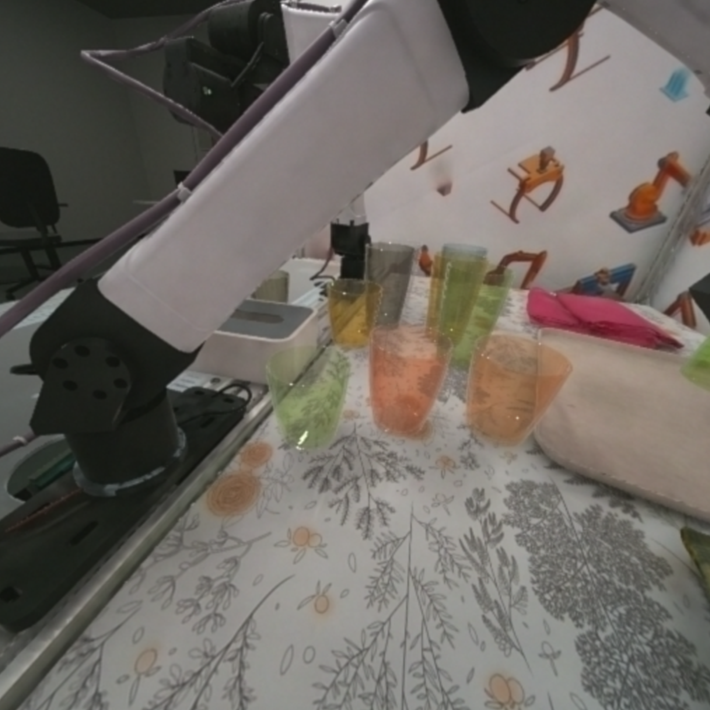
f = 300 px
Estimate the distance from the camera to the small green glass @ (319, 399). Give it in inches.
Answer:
~9.6 in.
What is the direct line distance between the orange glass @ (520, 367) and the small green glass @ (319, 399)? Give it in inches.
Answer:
~8.8 in.
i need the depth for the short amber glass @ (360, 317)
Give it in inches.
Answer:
~17.2 in.
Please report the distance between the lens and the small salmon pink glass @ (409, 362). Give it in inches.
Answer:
~9.8 in.
